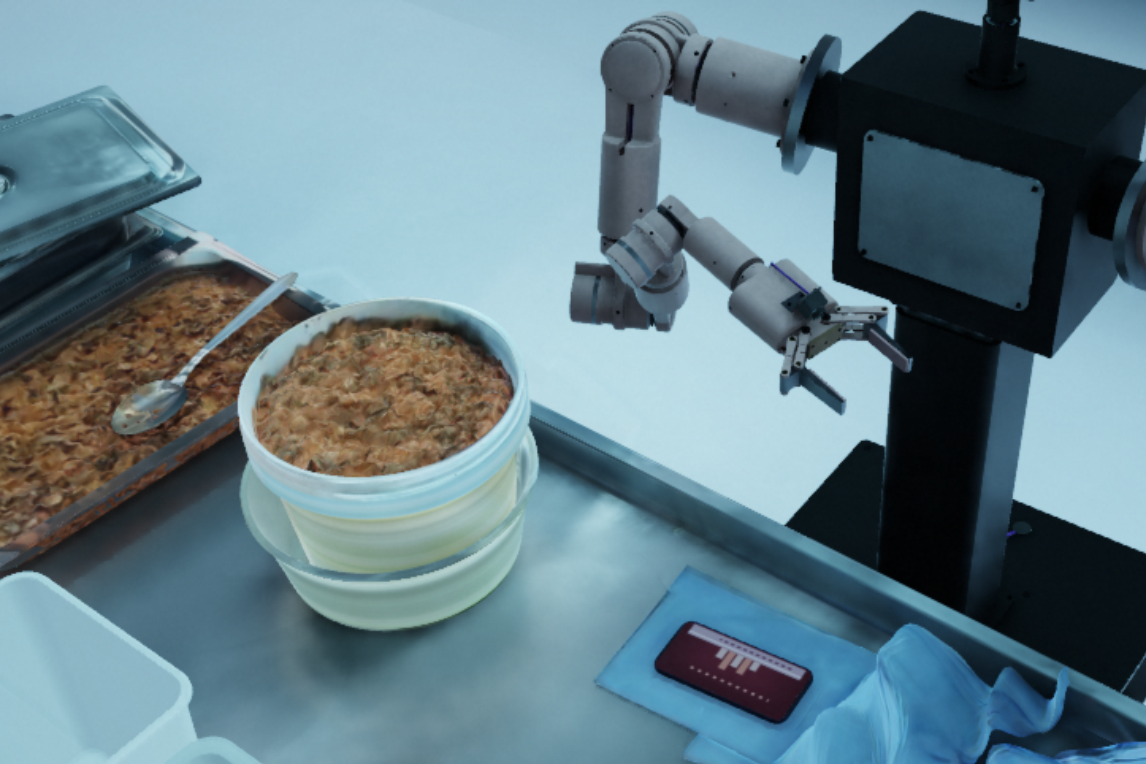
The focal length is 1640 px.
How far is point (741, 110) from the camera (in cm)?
195.4
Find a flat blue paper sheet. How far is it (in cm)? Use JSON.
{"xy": [715, 606], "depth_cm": 166.2}
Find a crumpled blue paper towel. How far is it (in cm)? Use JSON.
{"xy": [845, 753], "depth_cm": 149.4}
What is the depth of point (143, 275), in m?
2.061
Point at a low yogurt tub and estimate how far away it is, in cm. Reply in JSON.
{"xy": [424, 593], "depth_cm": 162.0}
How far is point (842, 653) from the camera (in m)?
1.605
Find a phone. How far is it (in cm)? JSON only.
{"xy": [731, 671], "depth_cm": 159.0}
